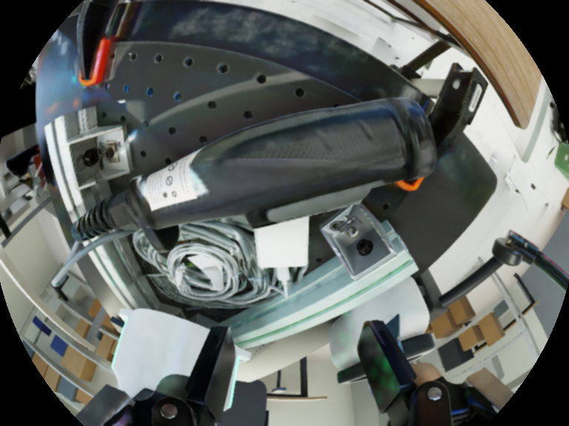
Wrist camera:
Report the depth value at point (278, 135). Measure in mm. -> 82 millimetres
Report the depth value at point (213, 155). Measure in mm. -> 83 millimetres
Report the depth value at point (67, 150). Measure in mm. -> 79 millimetres
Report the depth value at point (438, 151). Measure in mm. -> 99 millimetres
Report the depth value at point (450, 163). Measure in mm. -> 139 millimetres
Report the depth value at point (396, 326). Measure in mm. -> 130 millimetres
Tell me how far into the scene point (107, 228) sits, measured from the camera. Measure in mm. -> 100 millimetres
